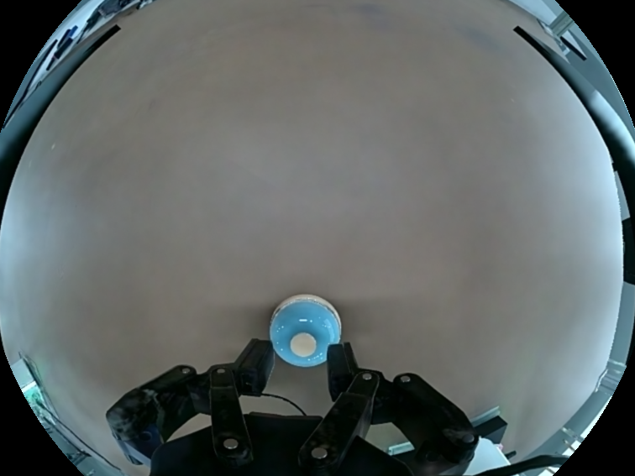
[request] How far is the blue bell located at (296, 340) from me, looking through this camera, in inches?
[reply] 6.4 inches.
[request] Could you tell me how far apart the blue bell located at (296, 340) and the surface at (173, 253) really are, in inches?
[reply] 6.0 inches.
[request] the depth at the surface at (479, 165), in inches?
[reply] 8.3 inches.
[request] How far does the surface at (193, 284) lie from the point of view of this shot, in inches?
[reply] 8.1 inches.
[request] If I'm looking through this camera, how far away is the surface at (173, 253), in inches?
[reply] 8.2 inches.
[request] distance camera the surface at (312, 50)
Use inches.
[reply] 8.6 inches.
